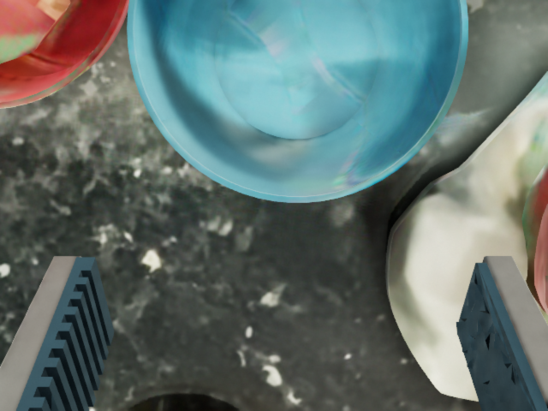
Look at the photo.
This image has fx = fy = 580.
Operator: Please tell me the depth of the point at <245, 139> as seen from the camera. Give it in centimetres. Number only.
Robot: 23.5
Operator: quick check: the point at <426, 115> or the point at <327, 9> closer to cam?
Robot: point at <426, 115>
Operator: Camera distance of the point at <263, 187>? Give it in centimetres. Number only.
Robot: 19.7
Operator: At what distance from the camera does the point at <426, 360> appear? Give it in centimetres. Number only.
Robot: 25.0
Operator: How long would a straight line from the point at <263, 187> to the point at <420, 294> be? Give it in centimetres. Number only.
Robot: 8.7
Operator: Could you estimate how far the point at <420, 294> is from the camera? Give it in centimetres. Number only.
Robot: 23.8
Operator: How far off is the point at <419, 336> from whoever took this picture? Give it in centimetres. Number only.
Robot: 24.6
